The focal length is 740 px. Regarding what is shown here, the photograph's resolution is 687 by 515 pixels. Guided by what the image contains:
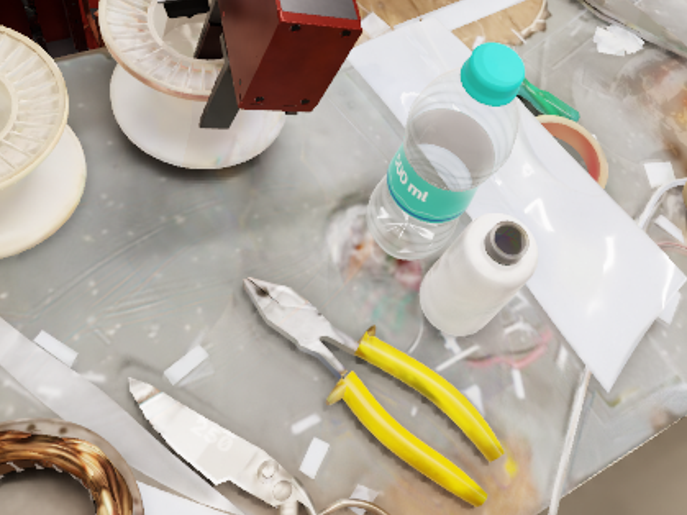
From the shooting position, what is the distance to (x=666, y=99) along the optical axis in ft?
2.37

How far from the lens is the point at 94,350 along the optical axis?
0.54 m

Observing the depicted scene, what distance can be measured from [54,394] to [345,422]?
19.6cm

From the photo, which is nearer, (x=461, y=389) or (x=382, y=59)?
(x=461, y=389)

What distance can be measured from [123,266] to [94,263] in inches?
0.80

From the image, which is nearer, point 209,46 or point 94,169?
point 209,46

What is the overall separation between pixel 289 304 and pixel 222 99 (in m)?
0.16

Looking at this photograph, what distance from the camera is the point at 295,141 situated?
2.066 ft

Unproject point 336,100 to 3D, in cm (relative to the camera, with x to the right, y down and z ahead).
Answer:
(-0.5, -14.0, 65.2)

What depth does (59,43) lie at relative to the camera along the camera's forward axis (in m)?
1.27

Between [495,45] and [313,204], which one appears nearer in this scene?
[495,45]

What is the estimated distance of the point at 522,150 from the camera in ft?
2.09

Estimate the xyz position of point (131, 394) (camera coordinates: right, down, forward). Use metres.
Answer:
(-0.143, 0.092, 0.535)

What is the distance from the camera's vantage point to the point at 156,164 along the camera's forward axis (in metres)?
0.60

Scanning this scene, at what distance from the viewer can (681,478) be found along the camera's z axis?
1.67 m

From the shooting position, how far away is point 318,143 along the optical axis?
633 millimetres

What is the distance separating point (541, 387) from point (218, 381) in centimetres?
24.9
